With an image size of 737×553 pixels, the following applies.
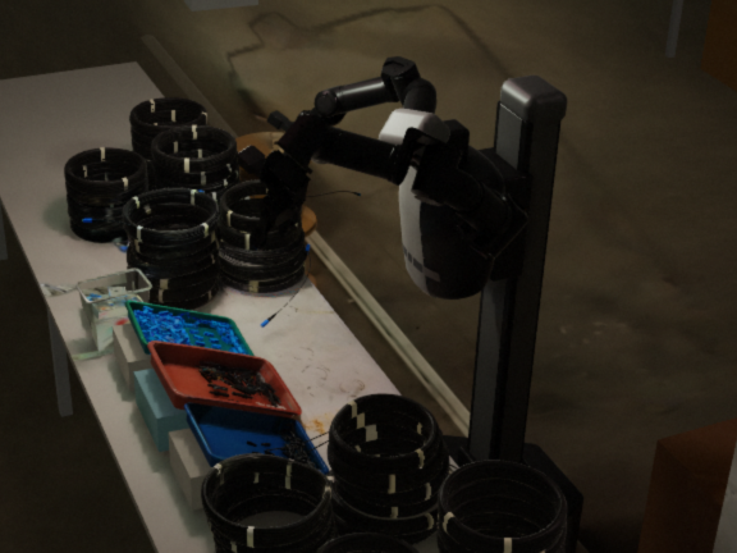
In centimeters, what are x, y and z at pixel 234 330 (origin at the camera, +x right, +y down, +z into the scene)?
(-36.3, 14.8, 349.4)

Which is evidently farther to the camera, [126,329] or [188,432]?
[126,329]

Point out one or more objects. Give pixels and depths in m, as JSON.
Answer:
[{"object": "ring", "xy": [248, 188], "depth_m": 3.783}, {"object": "clear plastic box", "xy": [101, 306], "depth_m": 3.361}, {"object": "blue tray", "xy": [216, 444], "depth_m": 2.952}]

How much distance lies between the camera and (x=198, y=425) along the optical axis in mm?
2920

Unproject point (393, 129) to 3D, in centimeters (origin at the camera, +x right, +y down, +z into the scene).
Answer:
(5.7, -33.6, 296.3)

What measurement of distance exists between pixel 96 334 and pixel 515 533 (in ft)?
4.321

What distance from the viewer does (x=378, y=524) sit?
2.784 metres

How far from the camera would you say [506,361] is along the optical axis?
10.966 ft

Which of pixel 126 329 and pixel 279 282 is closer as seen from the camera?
pixel 126 329

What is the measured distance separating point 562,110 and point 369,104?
28.52 inches

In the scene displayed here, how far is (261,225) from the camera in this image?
2.782m

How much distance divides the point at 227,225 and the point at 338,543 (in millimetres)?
1279

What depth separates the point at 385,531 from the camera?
2793mm

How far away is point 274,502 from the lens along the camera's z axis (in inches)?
113.79

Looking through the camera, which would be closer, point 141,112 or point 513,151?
point 513,151

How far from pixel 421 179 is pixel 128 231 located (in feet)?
3.846

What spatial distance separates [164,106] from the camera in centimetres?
429.7

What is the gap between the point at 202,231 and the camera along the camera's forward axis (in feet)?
11.502
